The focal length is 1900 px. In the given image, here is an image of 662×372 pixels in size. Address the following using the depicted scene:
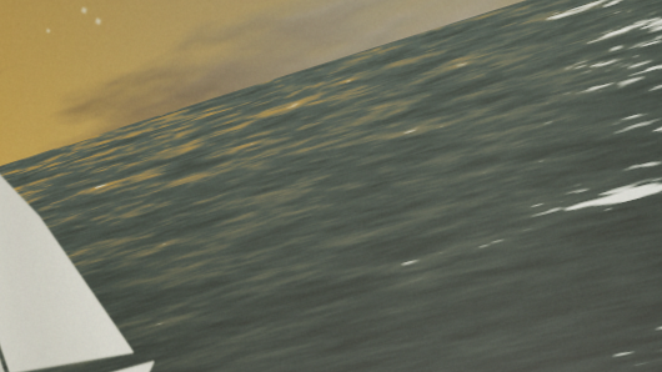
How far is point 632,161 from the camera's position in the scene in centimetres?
17.0

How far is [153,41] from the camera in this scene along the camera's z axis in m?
0.190

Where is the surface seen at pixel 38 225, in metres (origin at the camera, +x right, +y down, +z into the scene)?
(-0.030, 0.004, 0.200)

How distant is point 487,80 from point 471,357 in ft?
0.089

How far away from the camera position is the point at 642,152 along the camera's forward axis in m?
0.169

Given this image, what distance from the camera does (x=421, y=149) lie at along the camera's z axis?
17.9 cm

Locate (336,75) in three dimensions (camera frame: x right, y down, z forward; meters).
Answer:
(0.001, -0.011, 0.182)

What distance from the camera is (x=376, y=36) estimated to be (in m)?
0.179

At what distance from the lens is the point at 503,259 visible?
178mm

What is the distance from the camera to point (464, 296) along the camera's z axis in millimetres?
181

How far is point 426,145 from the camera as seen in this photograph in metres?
0.179

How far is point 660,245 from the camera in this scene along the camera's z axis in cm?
17.1

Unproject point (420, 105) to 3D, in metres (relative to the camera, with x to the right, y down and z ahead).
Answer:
(0.008, -0.008, 0.178)
